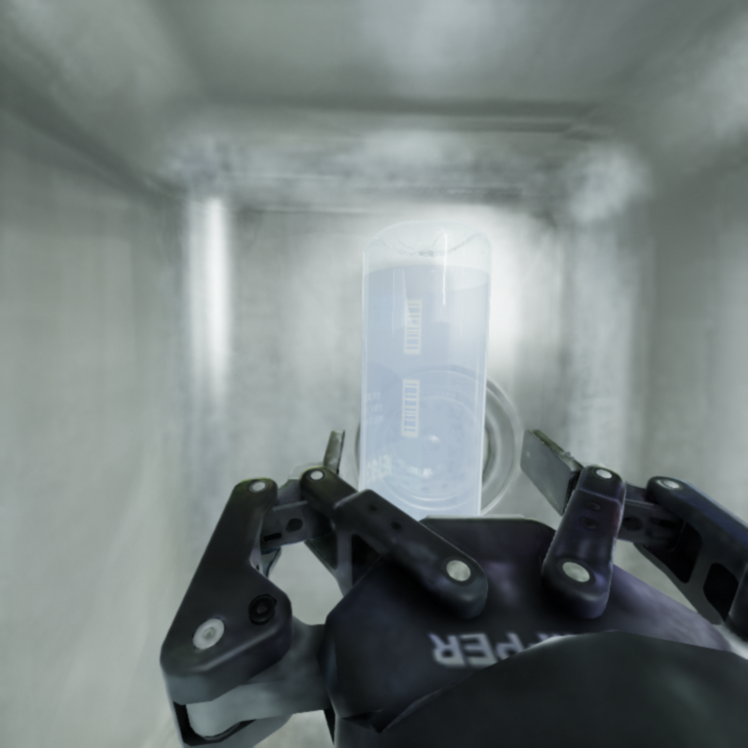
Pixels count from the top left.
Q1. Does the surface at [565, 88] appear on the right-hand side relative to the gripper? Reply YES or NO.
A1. YES.

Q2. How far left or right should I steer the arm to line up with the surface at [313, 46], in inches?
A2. Left: 2.2 inches.

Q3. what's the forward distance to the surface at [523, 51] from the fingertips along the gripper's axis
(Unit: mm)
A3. About 16 millimeters.

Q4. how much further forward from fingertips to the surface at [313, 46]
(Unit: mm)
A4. About 17 millimeters.

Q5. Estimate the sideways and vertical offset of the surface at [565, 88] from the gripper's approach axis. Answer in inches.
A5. Right: 2.6 inches / up: 6.6 inches.

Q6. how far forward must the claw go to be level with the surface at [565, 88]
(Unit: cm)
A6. About 3.5 centimeters.

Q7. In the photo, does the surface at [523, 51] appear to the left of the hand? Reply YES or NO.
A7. NO.

